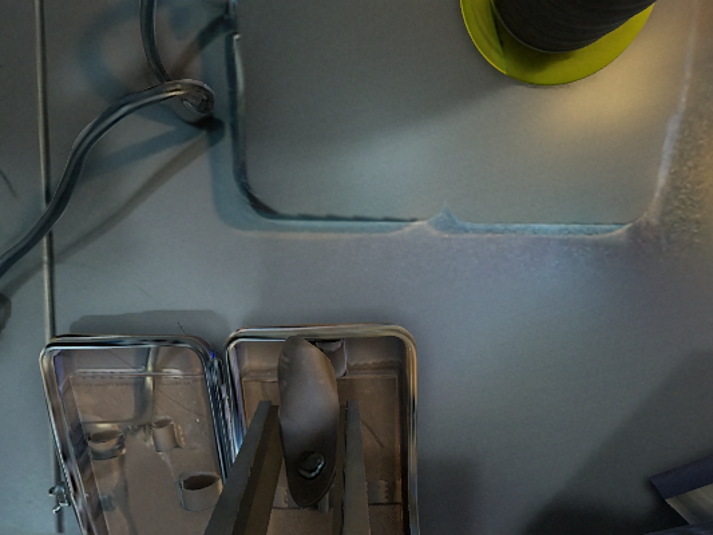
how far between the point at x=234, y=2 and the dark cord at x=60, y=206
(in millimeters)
105mm
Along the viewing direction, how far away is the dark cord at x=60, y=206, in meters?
0.120m
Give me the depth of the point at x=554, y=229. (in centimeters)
13.3cm
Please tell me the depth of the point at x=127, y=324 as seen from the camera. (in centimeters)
14.6cm
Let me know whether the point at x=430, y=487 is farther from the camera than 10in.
No
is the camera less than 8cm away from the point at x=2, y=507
No
